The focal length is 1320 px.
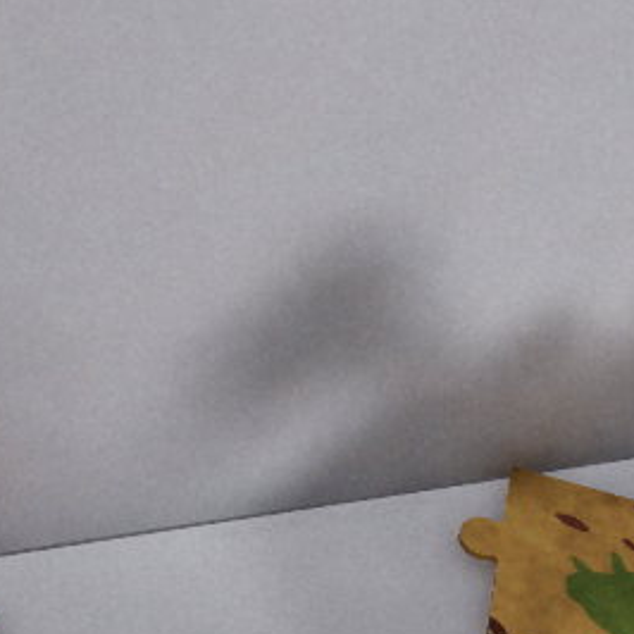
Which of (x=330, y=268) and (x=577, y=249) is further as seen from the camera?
(x=577, y=249)

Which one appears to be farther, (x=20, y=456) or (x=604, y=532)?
(x=604, y=532)

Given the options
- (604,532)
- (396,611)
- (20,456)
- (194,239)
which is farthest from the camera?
(604,532)

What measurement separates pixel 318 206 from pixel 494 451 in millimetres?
113

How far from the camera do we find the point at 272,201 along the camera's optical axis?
28.9cm

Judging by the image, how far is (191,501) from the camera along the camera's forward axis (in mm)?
349

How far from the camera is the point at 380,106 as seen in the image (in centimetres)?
28.0

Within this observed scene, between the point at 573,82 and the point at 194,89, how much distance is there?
0.283 ft

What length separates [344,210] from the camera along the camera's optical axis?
0.973 ft

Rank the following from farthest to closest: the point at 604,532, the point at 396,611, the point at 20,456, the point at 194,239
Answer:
the point at 604,532 → the point at 396,611 → the point at 20,456 → the point at 194,239

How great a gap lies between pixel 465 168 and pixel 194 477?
109mm

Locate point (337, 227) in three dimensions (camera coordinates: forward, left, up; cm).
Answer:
(29.9, -0.5, 2.0)

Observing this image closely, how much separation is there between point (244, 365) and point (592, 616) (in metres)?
0.113

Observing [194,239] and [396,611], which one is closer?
[194,239]

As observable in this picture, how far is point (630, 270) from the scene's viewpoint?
0.339 meters

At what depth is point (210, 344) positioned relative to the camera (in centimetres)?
31.2

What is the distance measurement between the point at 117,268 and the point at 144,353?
2.8 cm

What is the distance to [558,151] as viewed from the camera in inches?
11.98

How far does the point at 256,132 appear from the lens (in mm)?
275

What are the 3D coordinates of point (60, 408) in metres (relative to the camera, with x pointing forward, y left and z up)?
(0.311, 0.060, -0.022)

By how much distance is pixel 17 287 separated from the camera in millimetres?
283

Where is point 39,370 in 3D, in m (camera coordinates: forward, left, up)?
(0.301, 0.063, -0.012)

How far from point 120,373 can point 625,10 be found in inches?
5.50
